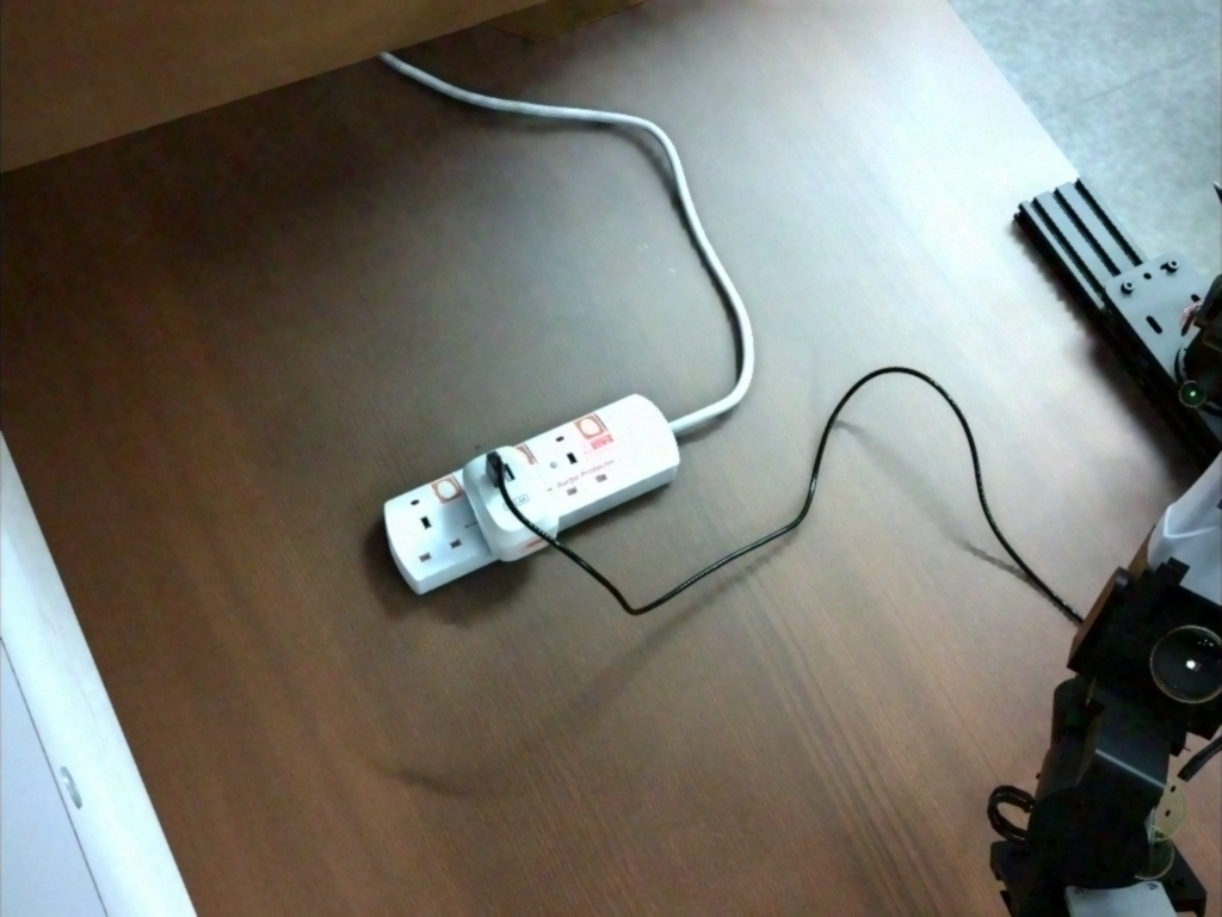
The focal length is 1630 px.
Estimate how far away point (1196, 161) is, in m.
2.203
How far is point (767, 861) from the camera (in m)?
1.016
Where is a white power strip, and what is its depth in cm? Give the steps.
Pixel: (584, 455)
Edge pixels: (582, 416), (621, 503)
Apparent span = sqrt((621 - 582)**2 + (503 - 416)**2) = 95 px
Actual span ~ 6.6 cm
Depth = focal length * actual span / apparent span = 1630 * 6.6 / 95 = 113.2 cm
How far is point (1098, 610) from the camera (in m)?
0.836
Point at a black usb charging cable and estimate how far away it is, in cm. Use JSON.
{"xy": [510, 504], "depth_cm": 96.8}
